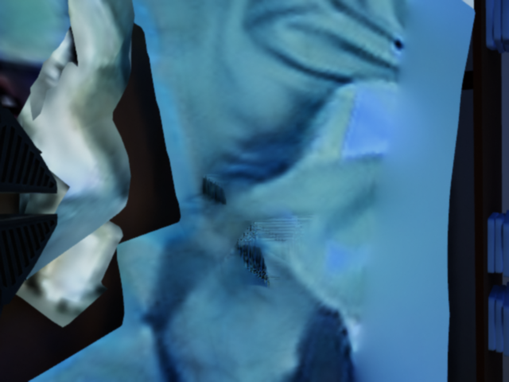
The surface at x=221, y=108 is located six inches from the end effector's fingertips.
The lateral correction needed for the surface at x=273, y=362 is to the right.
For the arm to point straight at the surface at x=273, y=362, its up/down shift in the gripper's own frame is three inches down.
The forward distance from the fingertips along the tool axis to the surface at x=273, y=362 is three inches.
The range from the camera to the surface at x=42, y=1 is nine inches.
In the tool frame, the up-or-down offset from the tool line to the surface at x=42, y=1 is three inches up.
